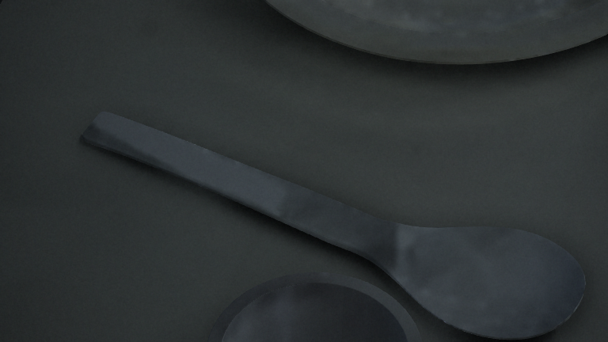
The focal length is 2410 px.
Query: Please tell me the depth of the plastic spoon at <492, 272> as seen from the camera. In inches, please. Roughly is fine.
Result: 24 in.
Query: Please tell me the depth of the spot at <177, 148> as seen from the camera. In inches, please. Roughly is fine.
Result: 26 in.
Query: Please tell me the depth of the spot at <412, 207> as seen from the camera. In inches, please. Roughly is fine.
Result: 25 in.
Query: Please tell me the depth of the spot at <592, 290> as seen from the camera. In inches, please. Roughly is fine.
Result: 24 in.
Query: Please tell me the depth of the spot at <42, 119> as seen from the camera. In inches, please. Roughly is fine.
Result: 26 in.
Query: Please tell me the depth of the spot at <455, 96> as seen from the camera. In inches, please. Roughly is fine.
Result: 26 in.
Query: If I'm looking through this camera, how far away is the spot at <310, 241> (inches)? Roughly is fine.
Result: 25 in.
Query: How far is the spot at <42, 119> from the plastic spoon at <492, 272> (inches)? Roughly is fine.
Result: 5 in.
